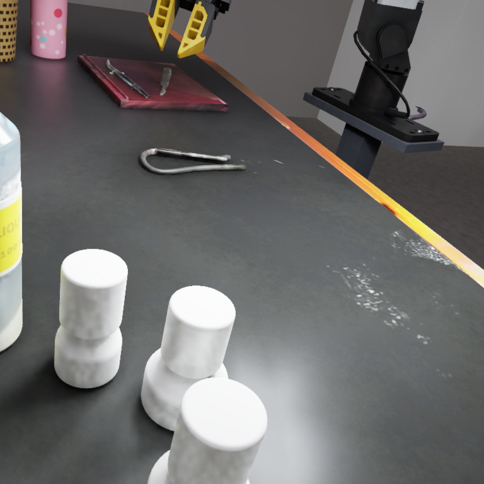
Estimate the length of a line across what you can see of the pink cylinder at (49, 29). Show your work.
Physical size ≈ 5.0 cm
Edge pixels: (30, 29), (66, 29)
Size in pixels = 66 − 30 = 36 px
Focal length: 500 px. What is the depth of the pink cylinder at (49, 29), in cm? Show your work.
Depth = focal length × physical size / size in pixels = 500 × 5.0 / 36 = 69.4 cm
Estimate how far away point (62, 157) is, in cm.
45.6
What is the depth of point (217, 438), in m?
0.154
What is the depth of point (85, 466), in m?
0.209
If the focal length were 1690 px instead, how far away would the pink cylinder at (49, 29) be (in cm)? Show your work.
Depth = focal length × physical size / size in pixels = 1690 × 5.0 / 36 = 234.7 cm
